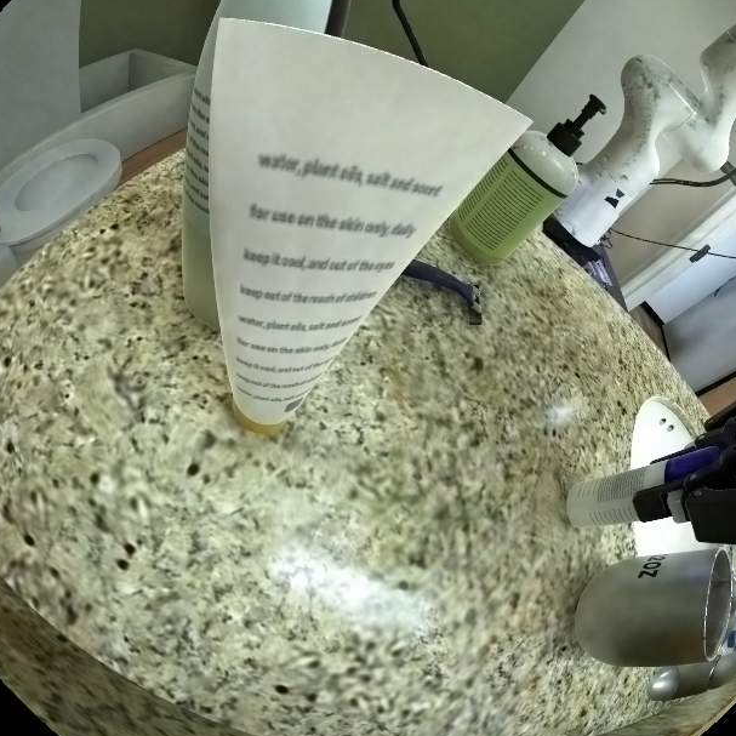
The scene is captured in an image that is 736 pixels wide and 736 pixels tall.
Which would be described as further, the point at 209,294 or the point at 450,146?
the point at 209,294

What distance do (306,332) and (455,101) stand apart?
0.068 metres

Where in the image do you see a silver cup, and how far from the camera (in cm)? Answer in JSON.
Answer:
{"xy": [650, 611], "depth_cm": 12.2}

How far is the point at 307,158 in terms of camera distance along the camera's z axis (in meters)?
0.050

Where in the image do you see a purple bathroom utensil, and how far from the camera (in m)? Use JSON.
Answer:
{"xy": [440, 275], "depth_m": 0.240}

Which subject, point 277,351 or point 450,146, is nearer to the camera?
point 450,146

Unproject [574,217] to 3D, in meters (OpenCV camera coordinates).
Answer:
(0.386, -0.277, 0.528)

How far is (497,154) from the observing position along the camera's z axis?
0.058m

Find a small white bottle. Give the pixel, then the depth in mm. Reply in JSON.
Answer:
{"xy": [597, 502], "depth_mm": 191}

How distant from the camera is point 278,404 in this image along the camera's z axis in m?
0.130

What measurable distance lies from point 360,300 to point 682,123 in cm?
66.6

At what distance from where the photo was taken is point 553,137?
19.9 centimetres

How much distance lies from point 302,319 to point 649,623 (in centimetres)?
25.0

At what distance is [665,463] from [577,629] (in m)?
0.133

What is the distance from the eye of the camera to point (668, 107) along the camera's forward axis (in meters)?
0.288

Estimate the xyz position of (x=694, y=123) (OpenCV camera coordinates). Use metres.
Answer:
(0.530, -0.387, 0.277)

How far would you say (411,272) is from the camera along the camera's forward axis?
0.779ft

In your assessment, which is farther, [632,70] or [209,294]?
[632,70]

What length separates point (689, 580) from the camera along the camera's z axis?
0.373 feet

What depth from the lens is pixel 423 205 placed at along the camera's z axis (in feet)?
0.217
